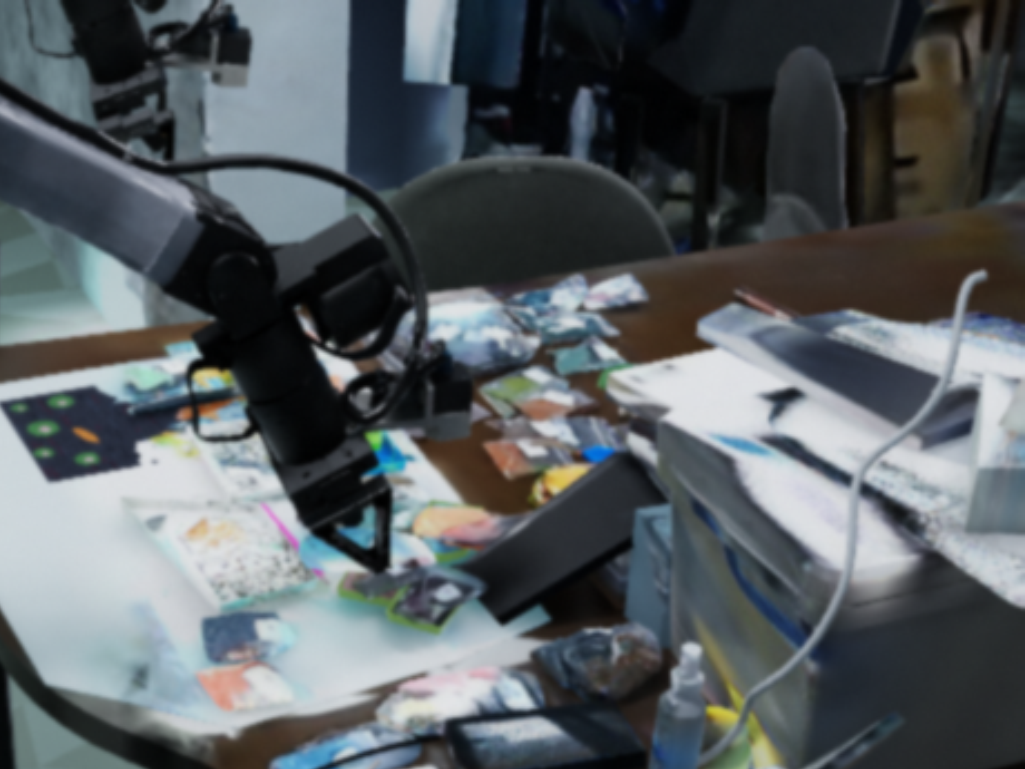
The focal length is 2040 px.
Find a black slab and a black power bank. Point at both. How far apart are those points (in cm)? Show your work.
Black slab: at (520, 558), depth ≈ 151.7 cm
Black power bank: at (524, 745), depth ≈ 134.6 cm
Difference across the image ≈ 12.2 cm
Depth difference = 151.7 - 134.6 = 17.1 cm
Total distance = sqrt(difference across the image^2 + depth difference^2) = sqrt(12.2^2 + 17.1^2) = 21.0 cm
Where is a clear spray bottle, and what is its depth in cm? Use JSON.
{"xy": [687, 723], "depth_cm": 126.7}
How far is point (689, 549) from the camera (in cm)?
135.7
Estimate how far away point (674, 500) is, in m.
1.360
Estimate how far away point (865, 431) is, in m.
1.313
